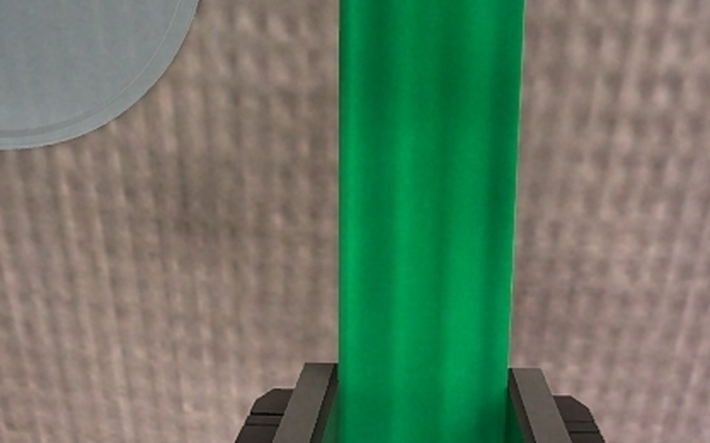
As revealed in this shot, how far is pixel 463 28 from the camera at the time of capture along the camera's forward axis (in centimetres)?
13.1

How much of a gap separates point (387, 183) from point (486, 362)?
0.033 metres

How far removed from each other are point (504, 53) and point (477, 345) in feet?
0.149

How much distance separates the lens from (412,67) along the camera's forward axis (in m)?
0.132

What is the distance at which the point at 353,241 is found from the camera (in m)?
0.138

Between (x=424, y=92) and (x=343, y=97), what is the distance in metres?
0.012

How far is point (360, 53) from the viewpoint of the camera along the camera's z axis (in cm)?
13.2

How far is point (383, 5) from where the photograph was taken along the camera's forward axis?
0.131 metres

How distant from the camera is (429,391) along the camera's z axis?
14.1cm

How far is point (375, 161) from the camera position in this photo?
0.443ft

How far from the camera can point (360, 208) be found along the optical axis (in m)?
0.137

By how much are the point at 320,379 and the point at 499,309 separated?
0.102ft

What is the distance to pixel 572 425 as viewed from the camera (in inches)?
5.32

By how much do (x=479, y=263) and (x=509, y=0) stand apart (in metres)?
0.040

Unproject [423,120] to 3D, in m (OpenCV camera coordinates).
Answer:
(0.010, -0.015, 0.133)

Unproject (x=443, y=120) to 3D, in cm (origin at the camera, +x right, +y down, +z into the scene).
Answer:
(1.3, -1.5, 13.3)

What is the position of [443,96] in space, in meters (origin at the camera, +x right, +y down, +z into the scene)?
(0.013, -0.019, 0.133)
